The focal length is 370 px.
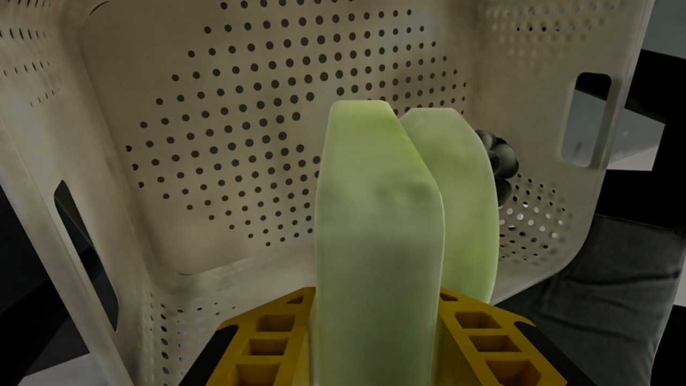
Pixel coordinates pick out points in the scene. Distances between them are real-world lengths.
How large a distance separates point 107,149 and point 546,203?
1.195ft

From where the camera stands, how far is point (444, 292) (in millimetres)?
125

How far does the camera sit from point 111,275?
193 millimetres

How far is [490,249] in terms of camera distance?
0.484ft

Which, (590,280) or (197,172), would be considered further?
(590,280)

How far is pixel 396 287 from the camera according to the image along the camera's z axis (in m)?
0.100

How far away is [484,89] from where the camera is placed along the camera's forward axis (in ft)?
1.232

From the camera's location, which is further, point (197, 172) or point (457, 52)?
point (457, 52)

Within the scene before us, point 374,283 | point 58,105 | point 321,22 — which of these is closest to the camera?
point 374,283

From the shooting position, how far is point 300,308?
116 mm

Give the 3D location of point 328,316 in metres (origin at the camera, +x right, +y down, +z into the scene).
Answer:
(-0.004, 0.035, 0.105)

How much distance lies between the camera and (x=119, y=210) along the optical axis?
0.252m

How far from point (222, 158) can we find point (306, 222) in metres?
0.102

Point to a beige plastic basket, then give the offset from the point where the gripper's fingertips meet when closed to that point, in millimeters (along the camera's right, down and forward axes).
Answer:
(96, 59), offset (-165, -123, 97)

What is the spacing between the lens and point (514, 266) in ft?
1.081

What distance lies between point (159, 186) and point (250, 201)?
0.072 m

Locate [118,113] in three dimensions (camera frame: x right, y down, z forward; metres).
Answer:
(-0.152, -0.053, 0.251)

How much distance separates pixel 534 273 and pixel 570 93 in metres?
0.152
